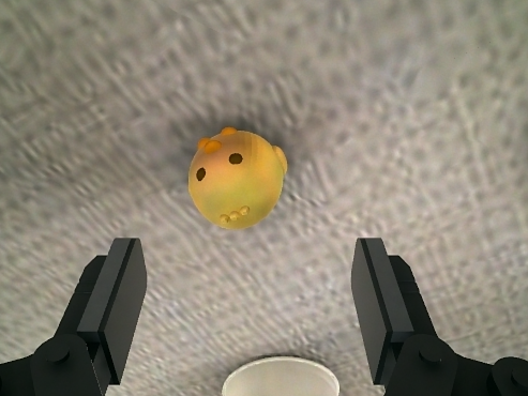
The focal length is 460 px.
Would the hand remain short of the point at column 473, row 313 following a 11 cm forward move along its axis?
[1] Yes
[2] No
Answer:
[2]
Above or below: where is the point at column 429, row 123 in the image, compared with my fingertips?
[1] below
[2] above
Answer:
[2]
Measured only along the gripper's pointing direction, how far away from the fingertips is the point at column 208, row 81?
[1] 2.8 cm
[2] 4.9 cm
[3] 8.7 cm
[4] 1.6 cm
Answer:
[2]
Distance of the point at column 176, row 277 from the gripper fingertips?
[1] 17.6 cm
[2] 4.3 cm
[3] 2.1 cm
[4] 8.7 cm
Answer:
[4]
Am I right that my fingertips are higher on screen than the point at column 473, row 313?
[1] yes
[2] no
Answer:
[1]
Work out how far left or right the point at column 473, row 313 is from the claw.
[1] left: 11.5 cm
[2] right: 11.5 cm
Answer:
[2]
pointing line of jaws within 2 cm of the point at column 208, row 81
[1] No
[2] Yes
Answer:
[1]
